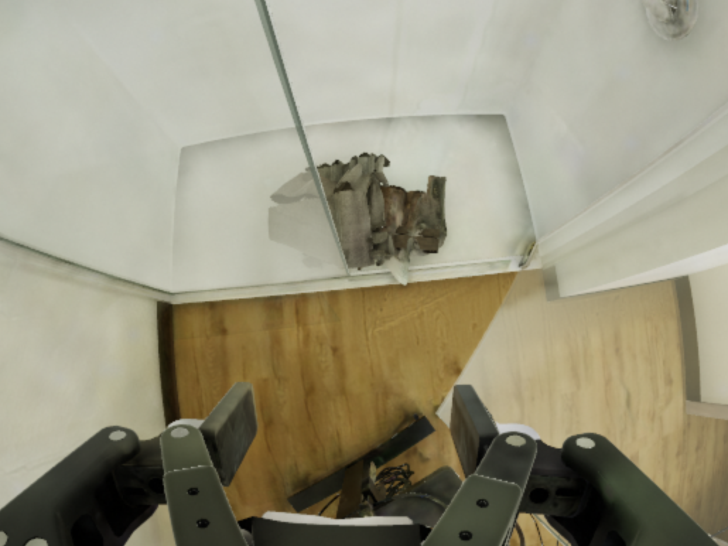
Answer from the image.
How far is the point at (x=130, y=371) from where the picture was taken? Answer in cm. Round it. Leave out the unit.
103
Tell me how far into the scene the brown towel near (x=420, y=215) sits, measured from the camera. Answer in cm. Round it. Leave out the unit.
131
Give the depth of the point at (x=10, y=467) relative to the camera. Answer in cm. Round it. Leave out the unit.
45
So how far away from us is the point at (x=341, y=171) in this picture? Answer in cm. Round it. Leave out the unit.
134
